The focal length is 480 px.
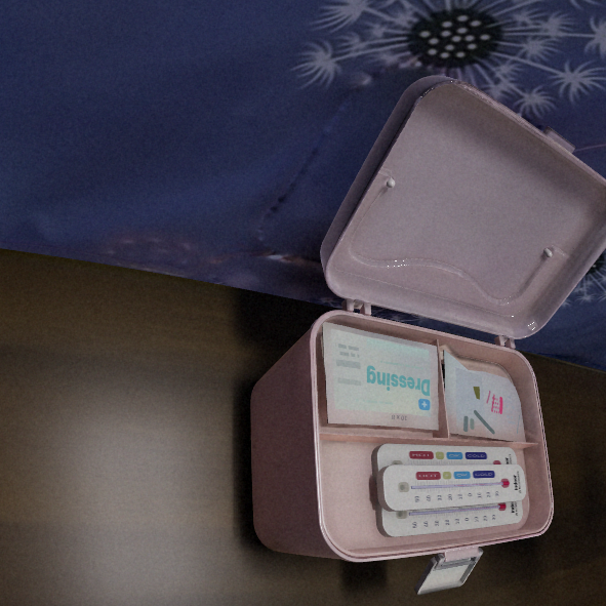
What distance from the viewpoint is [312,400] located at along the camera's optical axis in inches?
11.22

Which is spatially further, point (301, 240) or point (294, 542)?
point (301, 240)

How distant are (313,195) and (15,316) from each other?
0.836 ft

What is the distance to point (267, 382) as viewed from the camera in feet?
1.209

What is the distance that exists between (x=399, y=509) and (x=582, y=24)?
31.8 cm

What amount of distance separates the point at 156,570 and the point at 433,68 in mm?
397

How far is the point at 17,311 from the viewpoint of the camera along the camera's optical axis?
353mm

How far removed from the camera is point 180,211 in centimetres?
36.7

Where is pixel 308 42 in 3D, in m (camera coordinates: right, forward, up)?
(-0.001, 0.244, 0.145)

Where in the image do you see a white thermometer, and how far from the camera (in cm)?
(402, 492), 29.0 cm

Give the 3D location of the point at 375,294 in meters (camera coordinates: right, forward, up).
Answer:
(0.052, 0.344, 0.006)

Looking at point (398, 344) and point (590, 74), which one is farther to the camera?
point (398, 344)

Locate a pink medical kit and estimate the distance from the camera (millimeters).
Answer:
[512,256], 376 millimeters

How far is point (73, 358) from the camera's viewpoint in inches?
14.13

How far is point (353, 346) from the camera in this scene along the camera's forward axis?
322mm

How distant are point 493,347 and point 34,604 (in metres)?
0.415

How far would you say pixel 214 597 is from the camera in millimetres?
322

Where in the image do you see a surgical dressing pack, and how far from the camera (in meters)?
(401,389), 0.329 meters

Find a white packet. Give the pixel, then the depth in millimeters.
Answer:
[467, 413], 354 millimeters

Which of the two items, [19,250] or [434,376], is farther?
[19,250]

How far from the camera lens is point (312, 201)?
14.22 inches
